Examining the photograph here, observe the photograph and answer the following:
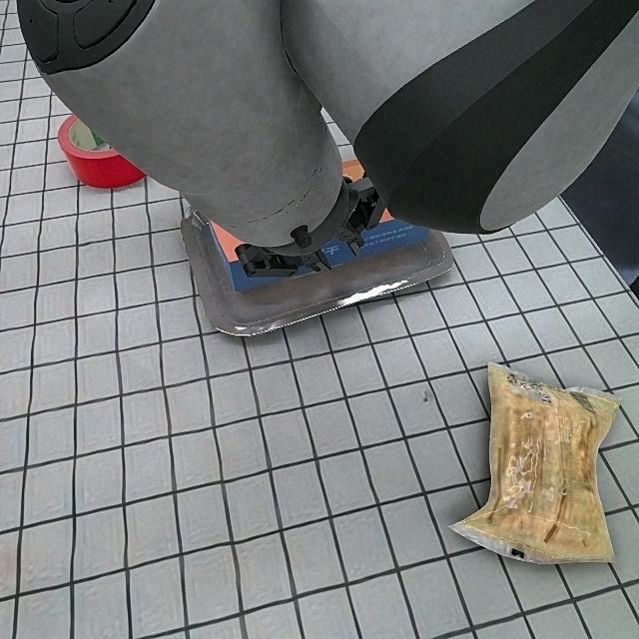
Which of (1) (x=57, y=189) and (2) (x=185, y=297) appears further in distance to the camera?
(1) (x=57, y=189)

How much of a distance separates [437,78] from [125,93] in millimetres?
100

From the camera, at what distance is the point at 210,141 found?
200 mm

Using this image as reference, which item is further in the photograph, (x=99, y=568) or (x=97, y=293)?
(x=97, y=293)

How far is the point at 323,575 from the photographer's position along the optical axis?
380mm

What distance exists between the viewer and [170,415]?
17.66 inches

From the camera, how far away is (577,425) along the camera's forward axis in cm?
40.5

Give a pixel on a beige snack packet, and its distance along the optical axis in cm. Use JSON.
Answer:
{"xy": [556, 473], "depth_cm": 38.3}

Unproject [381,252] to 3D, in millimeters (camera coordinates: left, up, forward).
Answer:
(-63, 68, 527)

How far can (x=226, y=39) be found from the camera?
0.17 metres

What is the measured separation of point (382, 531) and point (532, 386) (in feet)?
0.57

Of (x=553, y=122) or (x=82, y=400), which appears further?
(x=82, y=400)

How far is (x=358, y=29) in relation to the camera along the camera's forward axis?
17.4 centimetres

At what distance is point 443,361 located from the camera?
18.87 inches

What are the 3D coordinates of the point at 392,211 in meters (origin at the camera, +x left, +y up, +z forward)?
(-0.028, 0.041, 0.200)

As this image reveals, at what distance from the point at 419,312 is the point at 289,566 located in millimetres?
257

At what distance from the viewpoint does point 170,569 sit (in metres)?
0.38

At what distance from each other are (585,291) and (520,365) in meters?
0.12
